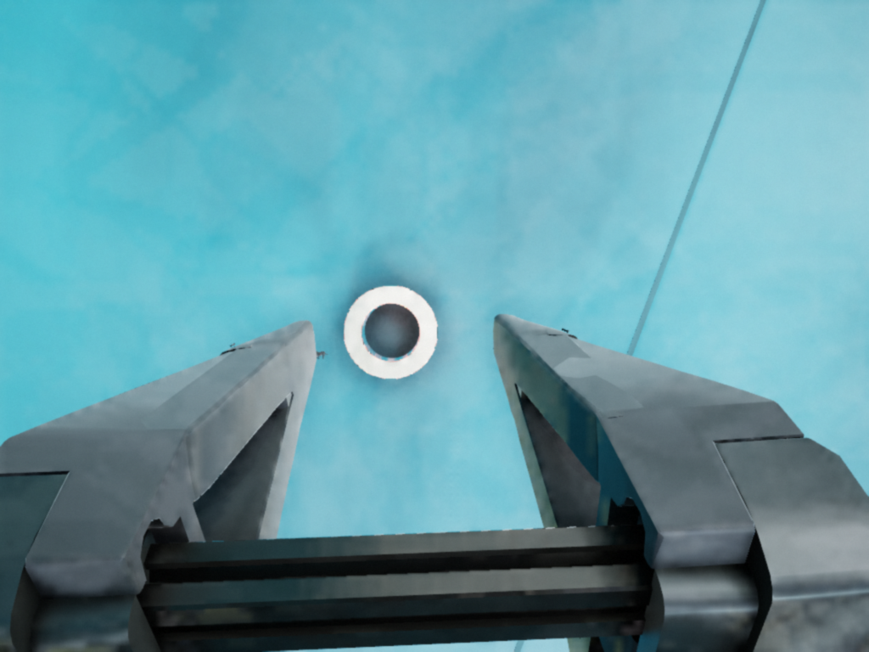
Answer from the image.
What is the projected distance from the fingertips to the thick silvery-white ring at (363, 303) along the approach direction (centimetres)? The thick silvery-white ring at (363, 303) is 2.0 centimetres ahead.
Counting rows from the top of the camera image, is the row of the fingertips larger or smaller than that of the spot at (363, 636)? The row number is smaller for the fingertips.
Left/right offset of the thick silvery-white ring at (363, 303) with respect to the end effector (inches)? 0.4 inches to the left to line up with the thick silvery-white ring at (363, 303).
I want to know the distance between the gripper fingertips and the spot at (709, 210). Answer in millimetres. The gap is 96 millimetres.
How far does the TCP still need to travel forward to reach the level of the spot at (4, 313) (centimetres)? Still 2.9 centimetres.
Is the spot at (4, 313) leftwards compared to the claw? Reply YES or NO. YES
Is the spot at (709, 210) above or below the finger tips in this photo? The spot at (709, 210) appears above the finger tips in the photo.
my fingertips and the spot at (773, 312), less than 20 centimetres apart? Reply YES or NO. YES
